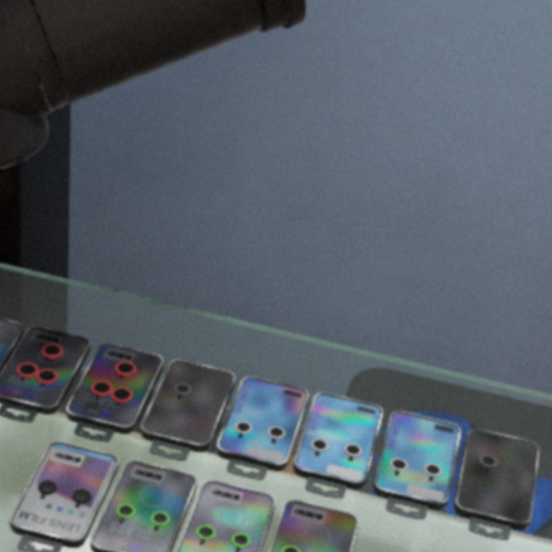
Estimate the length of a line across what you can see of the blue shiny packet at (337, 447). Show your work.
Actual size ≈ 5.6 cm
Endpoints: (300, 438), (373, 456)
Size in pixels = √((373 - 300)² + (456 - 438)²) = 75 px
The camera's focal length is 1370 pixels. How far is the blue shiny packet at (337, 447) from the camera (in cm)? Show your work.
Depth = focal length · actual size / size in pixels = 1370 · 5.6 / 75 = 102.3 cm
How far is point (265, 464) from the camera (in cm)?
101.0
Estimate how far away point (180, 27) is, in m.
0.748
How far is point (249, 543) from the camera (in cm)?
94.4
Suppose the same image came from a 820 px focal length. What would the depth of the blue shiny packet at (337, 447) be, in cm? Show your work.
Depth = focal length · actual size / size in pixels = 820 · 5.6 / 75 = 61.2 cm
